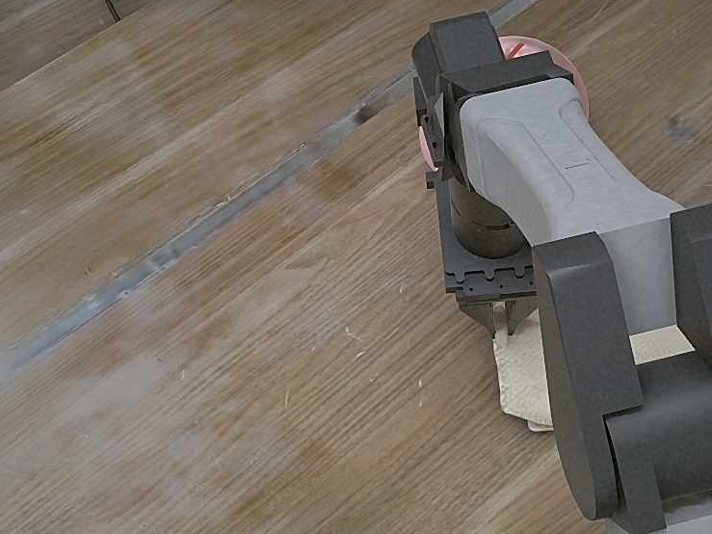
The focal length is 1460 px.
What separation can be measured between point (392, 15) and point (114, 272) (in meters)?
0.37

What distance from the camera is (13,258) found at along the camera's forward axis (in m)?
1.17

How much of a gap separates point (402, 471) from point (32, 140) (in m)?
0.47

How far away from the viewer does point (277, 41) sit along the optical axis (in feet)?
4.32

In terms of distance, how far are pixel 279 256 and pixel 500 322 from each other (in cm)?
19.7

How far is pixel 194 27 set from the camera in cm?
133.9

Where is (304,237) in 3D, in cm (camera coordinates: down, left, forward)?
(-2.3, 4.0, 115.4)

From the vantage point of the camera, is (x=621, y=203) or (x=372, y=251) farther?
(x=372, y=251)

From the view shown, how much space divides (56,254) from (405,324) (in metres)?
0.29

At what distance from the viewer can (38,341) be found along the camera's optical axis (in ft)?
3.63

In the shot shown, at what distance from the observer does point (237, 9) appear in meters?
1.35

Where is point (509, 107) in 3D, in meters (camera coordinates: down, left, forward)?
(-0.085, -0.081, 0.772)

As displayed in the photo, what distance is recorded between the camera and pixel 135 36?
52.69 inches

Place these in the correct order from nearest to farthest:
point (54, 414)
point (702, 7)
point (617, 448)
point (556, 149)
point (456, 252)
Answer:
point (617, 448) < point (556, 149) < point (456, 252) < point (54, 414) < point (702, 7)

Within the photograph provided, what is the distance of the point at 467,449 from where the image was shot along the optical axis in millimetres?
1009

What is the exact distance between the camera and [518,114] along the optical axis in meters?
0.76

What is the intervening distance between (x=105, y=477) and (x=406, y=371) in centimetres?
22.6

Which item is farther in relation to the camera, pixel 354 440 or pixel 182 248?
pixel 182 248

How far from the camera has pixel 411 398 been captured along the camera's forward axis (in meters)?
1.04

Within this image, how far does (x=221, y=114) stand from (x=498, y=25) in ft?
0.86

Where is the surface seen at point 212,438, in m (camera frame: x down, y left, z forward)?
(0.121, 0.102, 1.034)

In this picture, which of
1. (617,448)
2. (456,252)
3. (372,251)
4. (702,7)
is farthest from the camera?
(702,7)

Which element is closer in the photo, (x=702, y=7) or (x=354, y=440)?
(x=354, y=440)
